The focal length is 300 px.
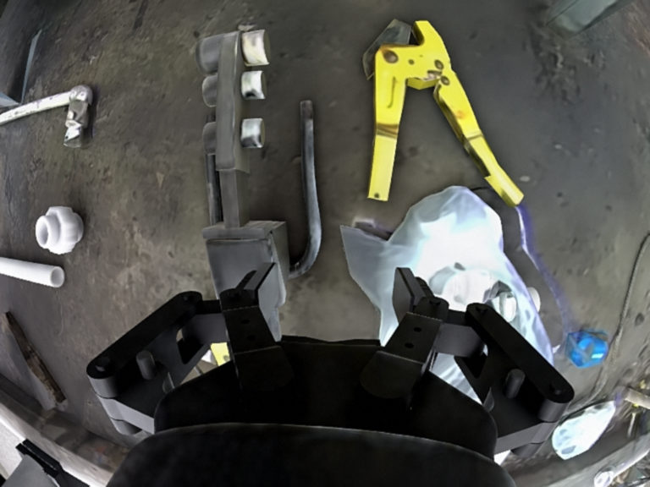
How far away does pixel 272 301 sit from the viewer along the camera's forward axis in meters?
0.146

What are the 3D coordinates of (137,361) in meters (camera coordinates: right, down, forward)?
(-0.054, 0.034, 0.069)

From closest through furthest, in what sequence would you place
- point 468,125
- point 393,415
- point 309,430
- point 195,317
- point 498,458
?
point 309,430 → point 393,415 → point 195,317 → point 498,458 → point 468,125

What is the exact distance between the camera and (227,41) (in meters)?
0.176

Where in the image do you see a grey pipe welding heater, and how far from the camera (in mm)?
(228,129), 180 mm

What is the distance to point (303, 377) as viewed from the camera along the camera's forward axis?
2.77 inches

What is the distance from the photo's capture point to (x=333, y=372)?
0.238 ft

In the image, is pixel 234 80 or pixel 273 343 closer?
pixel 273 343

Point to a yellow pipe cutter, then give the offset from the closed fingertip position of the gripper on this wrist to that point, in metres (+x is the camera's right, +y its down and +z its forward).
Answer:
(431, 65), offset (0.103, -0.204, 0.098)

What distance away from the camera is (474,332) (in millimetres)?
99

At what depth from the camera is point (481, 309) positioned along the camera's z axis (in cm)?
9.9

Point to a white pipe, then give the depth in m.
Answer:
[34, 273], 0.307 m

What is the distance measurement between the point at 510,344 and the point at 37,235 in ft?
1.568

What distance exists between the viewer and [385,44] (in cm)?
25.3

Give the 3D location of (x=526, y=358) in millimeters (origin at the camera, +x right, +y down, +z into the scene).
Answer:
(61, 35, 70)

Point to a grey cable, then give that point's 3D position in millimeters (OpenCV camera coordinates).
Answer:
(638, 259), at (495, 26, 279)

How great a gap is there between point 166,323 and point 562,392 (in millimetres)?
122

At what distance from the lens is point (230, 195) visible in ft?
0.622

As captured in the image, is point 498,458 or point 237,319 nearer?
point 237,319

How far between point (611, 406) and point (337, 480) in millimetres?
605

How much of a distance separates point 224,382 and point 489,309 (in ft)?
0.316
